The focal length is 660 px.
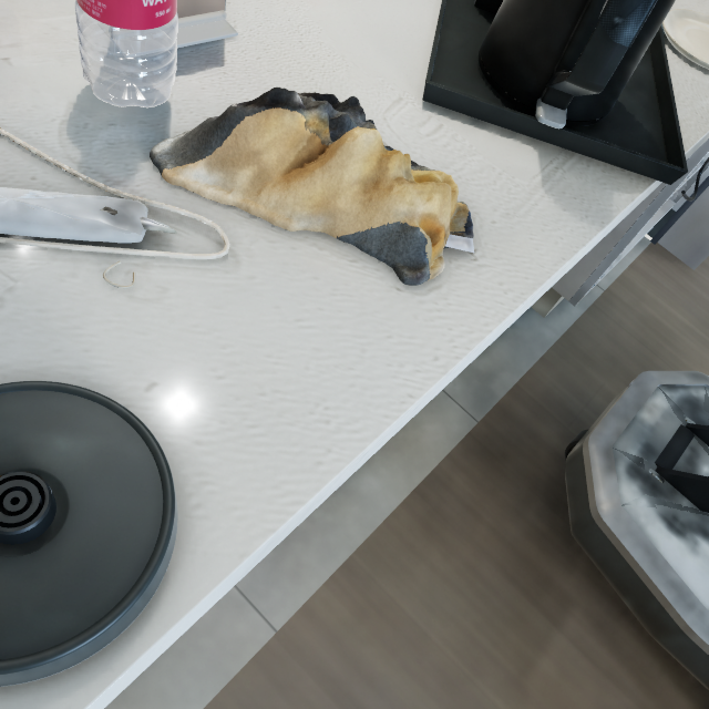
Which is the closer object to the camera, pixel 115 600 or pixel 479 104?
pixel 115 600

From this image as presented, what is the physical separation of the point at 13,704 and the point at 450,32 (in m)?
0.609

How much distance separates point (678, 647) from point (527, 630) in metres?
0.249

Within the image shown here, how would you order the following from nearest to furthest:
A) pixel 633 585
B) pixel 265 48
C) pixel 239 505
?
pixel 239 505, pixel 265 48, pixel 633 585

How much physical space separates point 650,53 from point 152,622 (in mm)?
714

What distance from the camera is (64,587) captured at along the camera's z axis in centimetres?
27.4

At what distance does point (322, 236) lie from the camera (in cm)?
44.5

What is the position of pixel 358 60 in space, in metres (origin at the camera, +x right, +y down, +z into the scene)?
(0.003, -0.252, 0.566)

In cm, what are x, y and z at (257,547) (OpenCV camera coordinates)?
(-4.7, 9.4, 32.2)

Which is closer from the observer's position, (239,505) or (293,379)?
(239,505)

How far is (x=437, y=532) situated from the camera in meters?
1.263

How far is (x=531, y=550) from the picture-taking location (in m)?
1.291

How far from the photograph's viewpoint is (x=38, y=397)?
315 mm

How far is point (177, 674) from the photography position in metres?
1.028

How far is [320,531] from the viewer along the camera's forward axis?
1208 mm

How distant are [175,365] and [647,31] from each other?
44.7 centimetres

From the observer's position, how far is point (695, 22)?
0.761 metres
